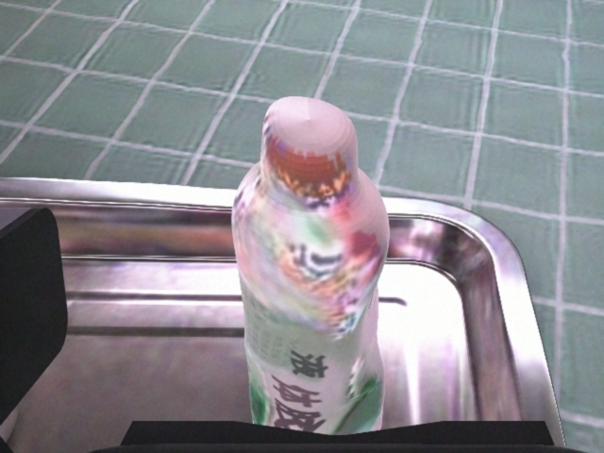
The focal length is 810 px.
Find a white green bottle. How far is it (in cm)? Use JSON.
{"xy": [324, 387], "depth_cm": 20.0}
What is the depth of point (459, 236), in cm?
29.8
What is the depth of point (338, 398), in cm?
20.5
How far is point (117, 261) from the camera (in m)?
0.297
